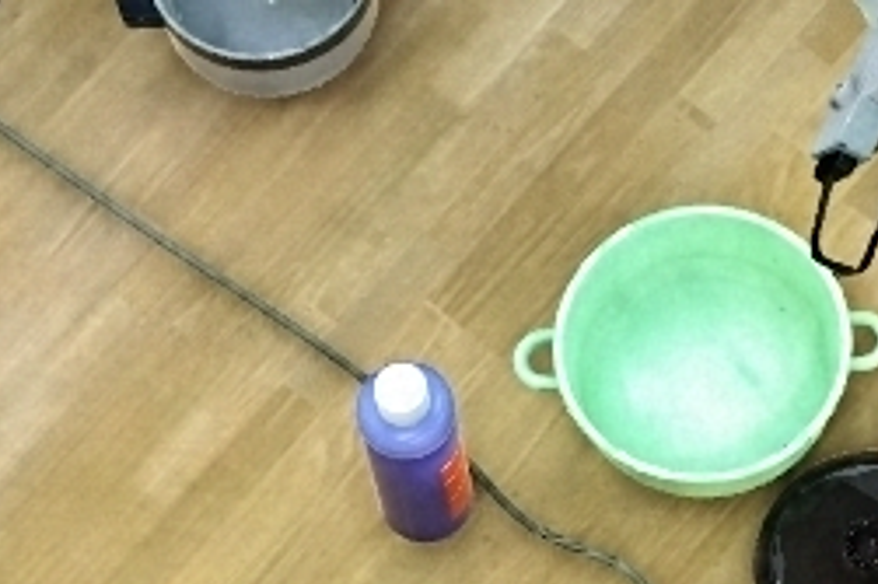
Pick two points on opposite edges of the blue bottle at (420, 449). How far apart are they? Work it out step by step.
Real size ≈ 4.8 cm
Edge pixels: (367, 462), (460, 441)
Size in the image = sqrt((460 - 367)^2 + (462 - 441)^2) = 95 px
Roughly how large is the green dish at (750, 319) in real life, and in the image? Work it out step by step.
Real size ≈ 15.7 cm
Edge pixels: (596, 248), (811, 446)
Size in the image = sqrt((811 - 596)^2 + (446 - 248)^2) = 292 px
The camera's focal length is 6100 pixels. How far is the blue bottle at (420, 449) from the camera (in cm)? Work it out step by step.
Distance from the camera = focal length * real size / size in the image = 6100 * 4.8 / 95 = 308.2 cm
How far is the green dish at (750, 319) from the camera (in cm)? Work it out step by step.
Distance from the camera = focal length * real size / size in the image = 6100 * 15.7 / 292 = 328.0 cm
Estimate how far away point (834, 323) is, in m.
3.176
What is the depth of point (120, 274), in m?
3.243
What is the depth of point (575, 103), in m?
3.265
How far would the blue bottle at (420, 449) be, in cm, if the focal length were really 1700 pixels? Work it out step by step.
Distance from the camera = focal length * real size / size in the image = 1700 * 4.8 / 95 = 85.9 cm
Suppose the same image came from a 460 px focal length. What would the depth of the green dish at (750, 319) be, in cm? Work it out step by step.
Distance from the camera = focal length * real size / size in the image = 460 * 15.7 / 292 = 24.7 cm
